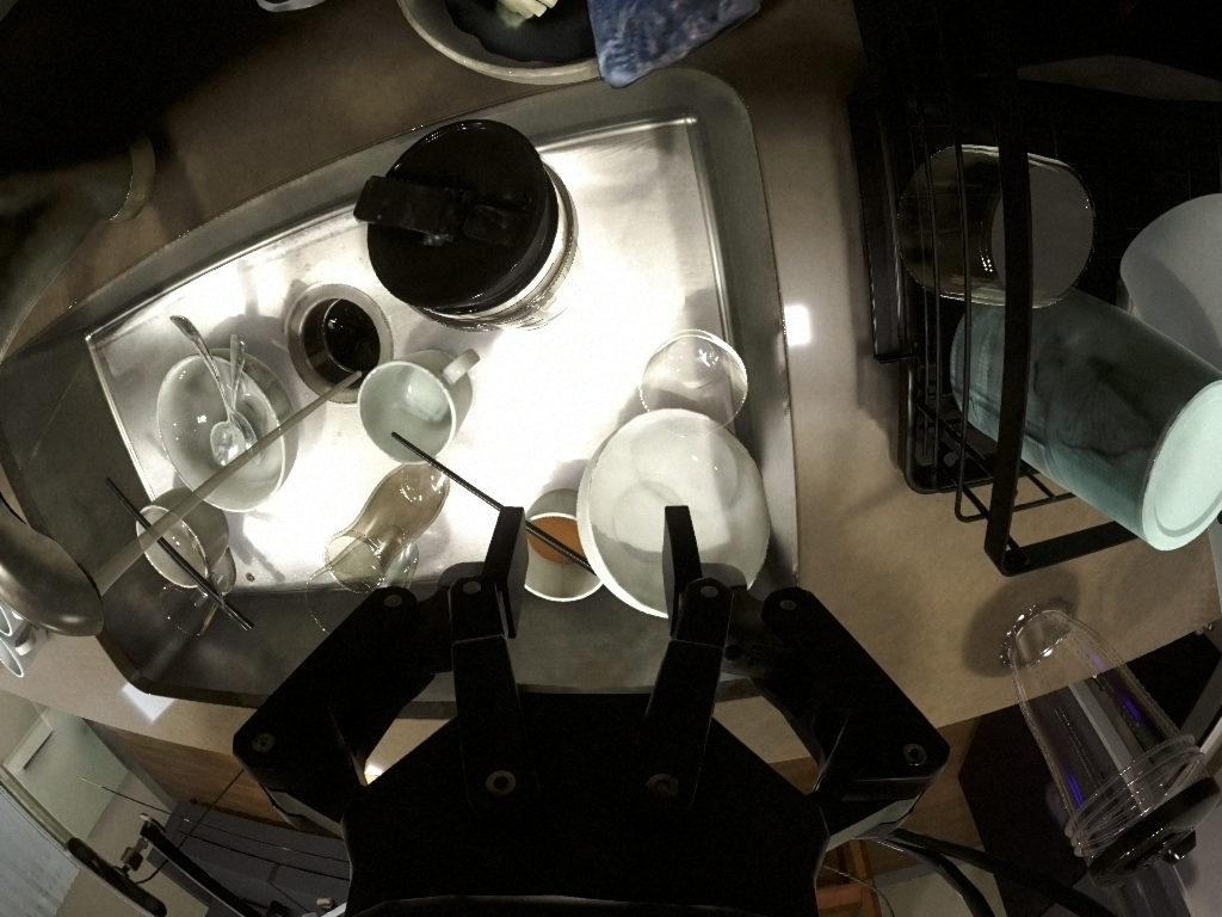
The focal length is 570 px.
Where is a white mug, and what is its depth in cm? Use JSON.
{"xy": [423, 400], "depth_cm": 42.7}
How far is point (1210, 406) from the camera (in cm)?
11.3
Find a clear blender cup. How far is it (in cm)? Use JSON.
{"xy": [1112, 755], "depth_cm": 20.8}
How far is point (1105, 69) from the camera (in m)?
0.124
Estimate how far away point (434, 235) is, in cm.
24.7
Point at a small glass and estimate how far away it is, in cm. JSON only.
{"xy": [705, 377], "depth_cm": 45.6}
